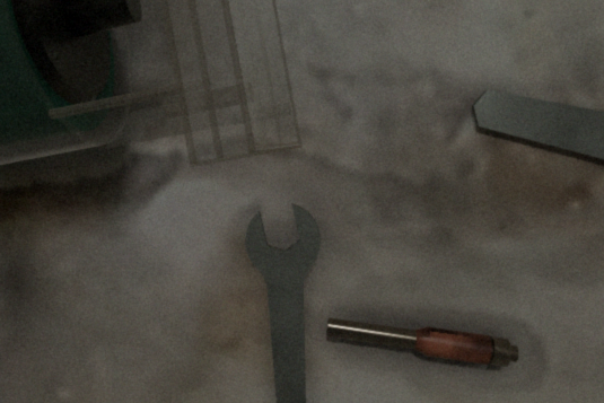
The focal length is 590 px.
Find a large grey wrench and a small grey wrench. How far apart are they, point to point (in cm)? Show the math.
Large grey wrench: pixel (537, 115), depth ~ 18.6 cm
Small grey wrench: pixel (289, 380), depth ~ 19.2 cm
Gap across the image ~ 11.7 cm
Depth gap = 19.2 - 18.6 = 0.6 cm
Straight-line distance = sqrt(gap across the image**2 + depth gap**2) = sqrt(11.7**2 + 0.6**2) = 11.7 cm
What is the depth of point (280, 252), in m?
0.192
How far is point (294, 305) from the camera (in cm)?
19.2
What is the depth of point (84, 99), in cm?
15.5
